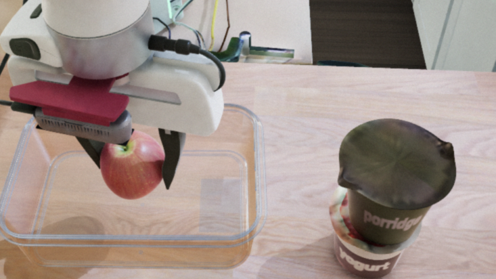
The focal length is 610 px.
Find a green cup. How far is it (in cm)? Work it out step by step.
Location: (388, 175)
Edge pixels: (349, 218), (427, 130)
Size in pixels = √((427 - 349)² + (218 - 130)²) = 118 px
True size ≈ 11.0 cm
Depth = focal length · true size / size in pixels = 610 · 11.0 / 118 = 56.9 cm
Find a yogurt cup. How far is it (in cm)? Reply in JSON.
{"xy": [362, 254], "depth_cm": 58.8}
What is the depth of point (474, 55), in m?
1.499
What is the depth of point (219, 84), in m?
0.521
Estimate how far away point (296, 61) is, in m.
1.058
